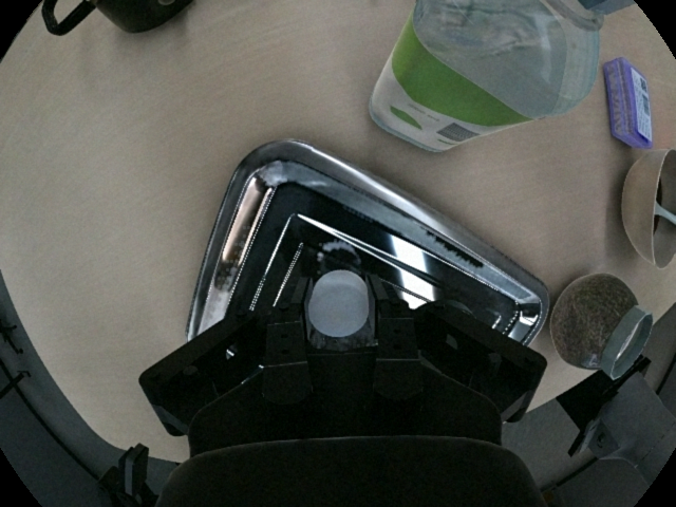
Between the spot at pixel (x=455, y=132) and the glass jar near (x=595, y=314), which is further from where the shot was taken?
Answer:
the glass jar near (x=595, y=314)
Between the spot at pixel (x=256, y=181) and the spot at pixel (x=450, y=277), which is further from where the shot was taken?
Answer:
the spot at pixel (x=450, y=277)
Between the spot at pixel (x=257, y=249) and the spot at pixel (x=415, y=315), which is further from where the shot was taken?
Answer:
the spot at pixel (x=257, y=249)
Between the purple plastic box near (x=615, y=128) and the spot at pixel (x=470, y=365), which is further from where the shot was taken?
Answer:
the purple plastic box near (x=615, y=128)
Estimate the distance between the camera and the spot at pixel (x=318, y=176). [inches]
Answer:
5.8 inches
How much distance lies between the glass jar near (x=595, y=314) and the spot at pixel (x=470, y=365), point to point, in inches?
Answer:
6.0 inches
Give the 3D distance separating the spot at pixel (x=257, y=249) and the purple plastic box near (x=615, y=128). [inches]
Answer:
13.0 inches
